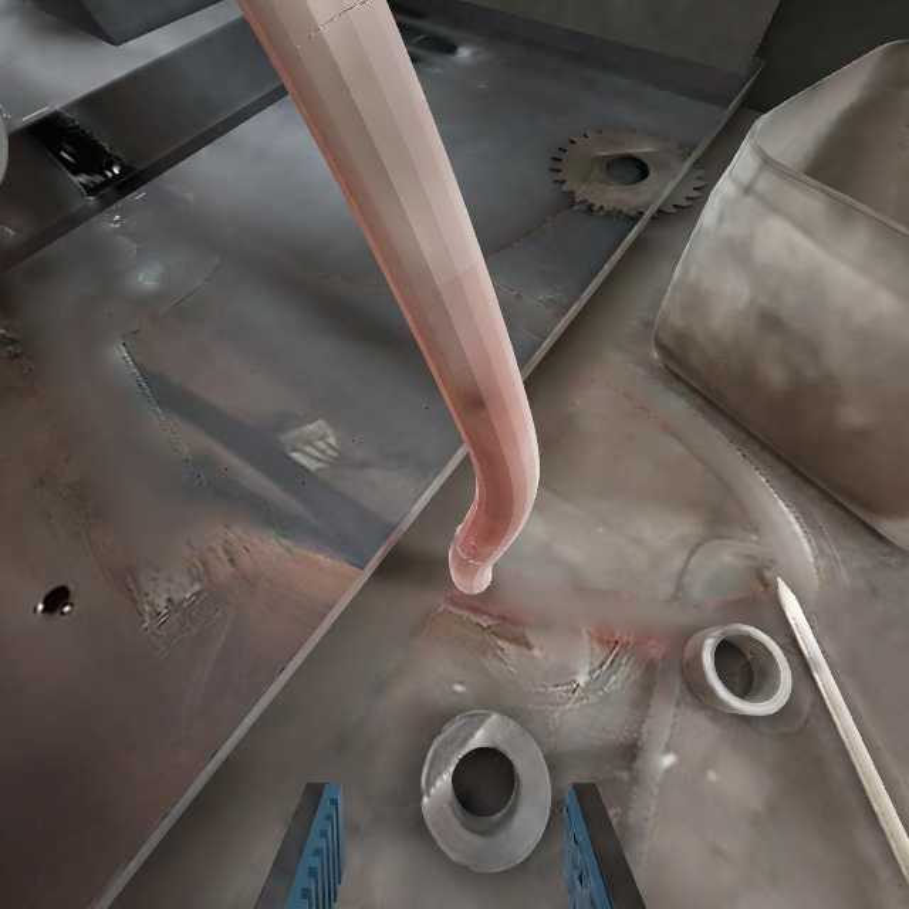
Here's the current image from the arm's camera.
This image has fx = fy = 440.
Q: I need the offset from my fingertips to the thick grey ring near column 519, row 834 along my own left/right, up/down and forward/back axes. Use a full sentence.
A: The three-part move needed to put the fingertips on the thick grey ring near column 519, row 834 is 2.1 centimetres to the right, 2.8 centimetres down and 2.3 centimetres forward.
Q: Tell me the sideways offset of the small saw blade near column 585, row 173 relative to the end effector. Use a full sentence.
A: Relative to the jaws, the side-to-side position of the small saw blade near column 585, row 173 is 9.3 centimetres to the right.
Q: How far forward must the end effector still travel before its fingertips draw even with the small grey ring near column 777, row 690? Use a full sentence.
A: The gripper's remaining advance to be level with the small grey ring near column 777, row 690 is 4.5 centimetres.
